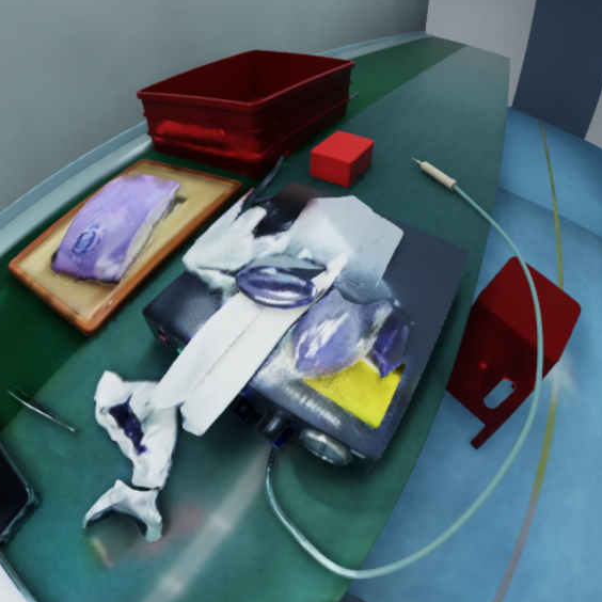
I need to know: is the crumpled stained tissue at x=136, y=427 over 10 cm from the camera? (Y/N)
Y

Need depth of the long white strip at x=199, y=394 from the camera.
24.6 cm.

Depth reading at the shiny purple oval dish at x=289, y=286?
The depth is 30.5 cm.

